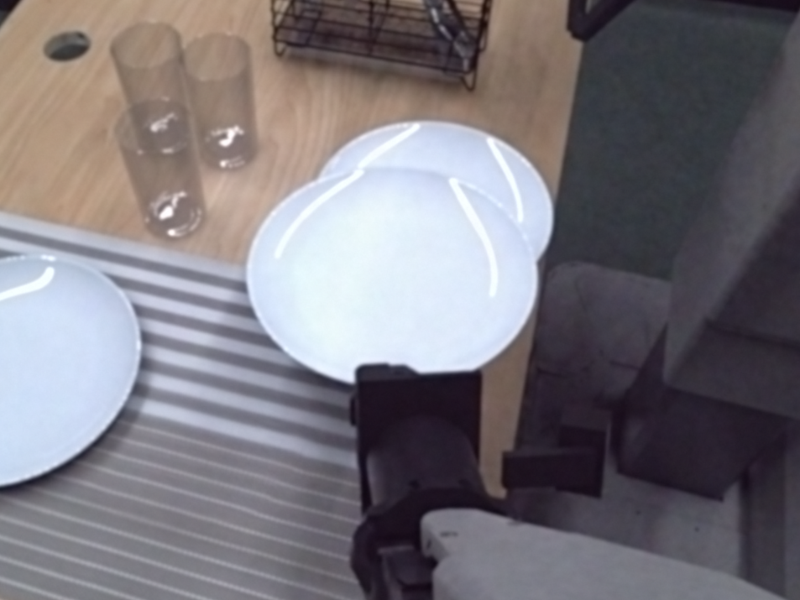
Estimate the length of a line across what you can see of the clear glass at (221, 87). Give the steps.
Real size ≈ 12.1 cm
Edges: (209, 32), (240, 167)
Apparent size = √((240 - 209)² + (167 - 32)²) = 139 px
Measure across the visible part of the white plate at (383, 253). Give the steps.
Real size ≈ 20.2 cm
Edges: (247, 288), (533, 254)
Apparent size = √((533 - 247)² + (288 - 254)²) = 288 px
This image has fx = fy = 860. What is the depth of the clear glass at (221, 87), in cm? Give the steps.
Distance from the camera = focal length × real size / apparent size = 860 × 12.1 / 139 = 74.9 cm
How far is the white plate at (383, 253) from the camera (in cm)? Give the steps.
Distance from the camera = focal length × real size / apparent size = 860 × 20.2 / 288 = 60.3 cm
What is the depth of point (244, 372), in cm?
65.5
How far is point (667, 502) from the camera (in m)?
1.012
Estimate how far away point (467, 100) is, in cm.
82.6
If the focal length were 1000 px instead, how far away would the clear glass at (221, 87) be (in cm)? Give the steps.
Distance from the camera = focal length × real size / apparent size = 1000 × 12.1 / 139 = 87.1 cm
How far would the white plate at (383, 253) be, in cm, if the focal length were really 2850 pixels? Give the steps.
Distance from the camera = focal length × real size / apparent size = 2850 × 20.2 / 288 = 199.9 cm
